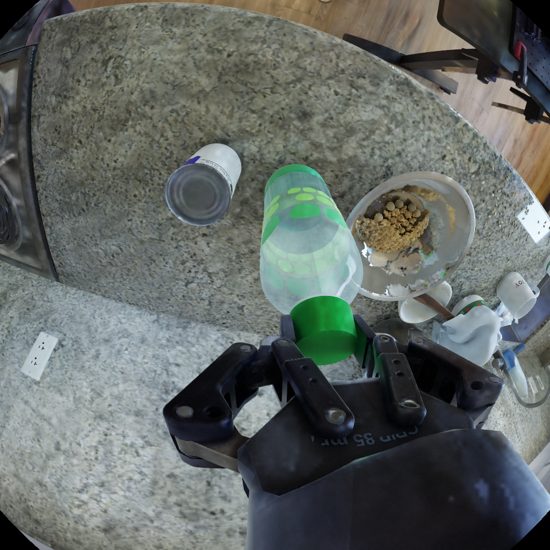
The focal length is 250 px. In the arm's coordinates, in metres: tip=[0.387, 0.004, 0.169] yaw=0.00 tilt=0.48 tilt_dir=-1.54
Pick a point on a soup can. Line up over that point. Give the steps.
Soup can: pixel (203, 176)
Going straight down, the gripper lands at: (295, 195)
Gap right in the image ≈ -0.105 m
Gap up in the image ≈ 0.054 m
Image right, in the arm's axes = (cos(yaw), sin(yaw)) = (cos(0.00), sin(0.00)) = (1.000, 0.000)
Image up, in the arm's axes = (-sin(yaw), cos(yaw)) = (0.000, 1.000)
Move = gap right × image right + gap up × image up = -0.105 × (1.000, 0.000) + 0.054 × (0.000, 1.000) = (-0.105, 0.054) m
Target = tip + move = (0.387, 0.004) + (-0.105, 0.054) = (0.282, 0.058) m
Distance to move = √((-0.105)² + 0.054²) = 0.118 m
Already lined up (within 0.02 m)? 0.118 ≥ 0.02, so no
